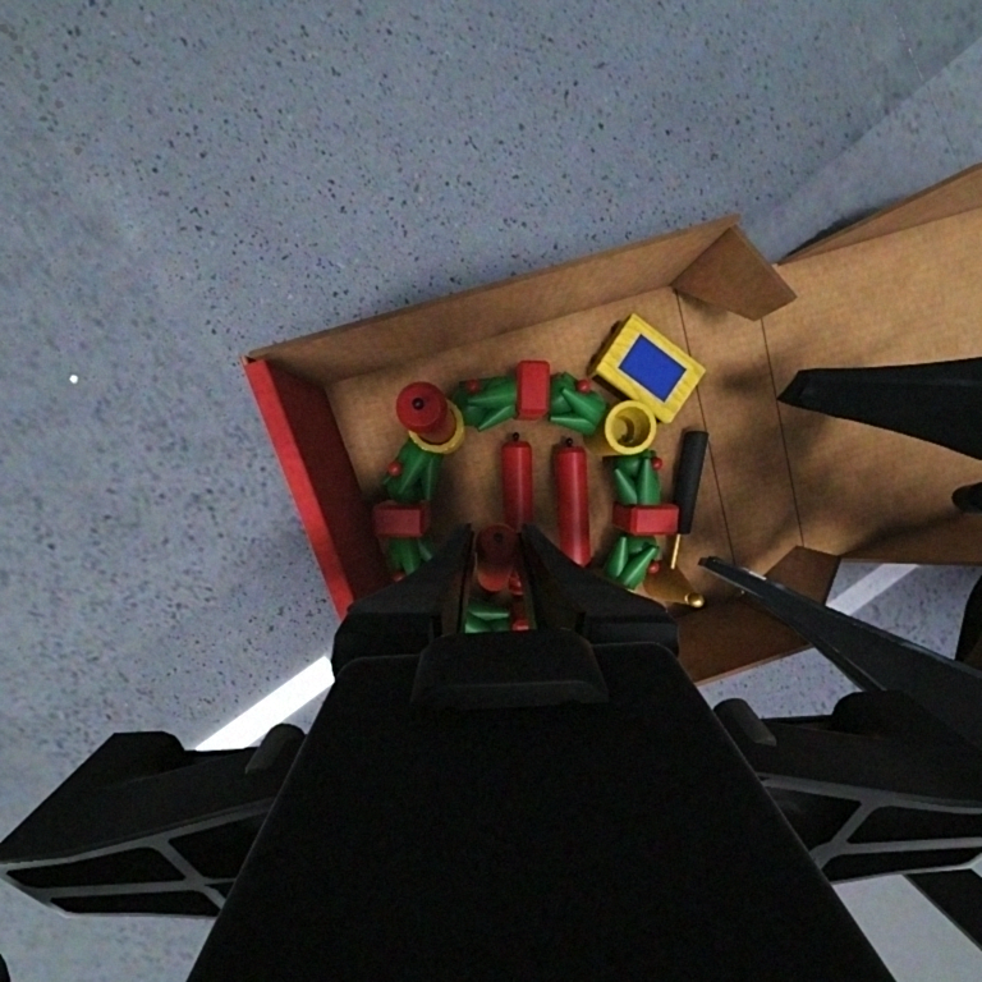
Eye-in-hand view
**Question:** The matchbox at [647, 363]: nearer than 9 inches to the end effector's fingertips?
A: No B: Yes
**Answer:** B

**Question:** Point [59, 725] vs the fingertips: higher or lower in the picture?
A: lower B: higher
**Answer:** A

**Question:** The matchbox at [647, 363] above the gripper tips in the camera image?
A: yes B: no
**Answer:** A

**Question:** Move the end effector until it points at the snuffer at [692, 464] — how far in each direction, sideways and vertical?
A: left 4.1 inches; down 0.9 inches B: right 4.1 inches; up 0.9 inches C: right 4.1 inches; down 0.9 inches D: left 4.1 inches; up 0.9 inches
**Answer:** B

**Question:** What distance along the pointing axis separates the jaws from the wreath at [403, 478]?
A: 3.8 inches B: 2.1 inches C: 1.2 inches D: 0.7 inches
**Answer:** D

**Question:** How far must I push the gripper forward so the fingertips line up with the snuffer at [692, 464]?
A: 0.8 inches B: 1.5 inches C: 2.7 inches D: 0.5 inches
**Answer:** B

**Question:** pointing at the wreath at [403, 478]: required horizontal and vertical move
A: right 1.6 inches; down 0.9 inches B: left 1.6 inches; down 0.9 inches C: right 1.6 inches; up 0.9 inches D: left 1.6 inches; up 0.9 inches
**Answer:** D

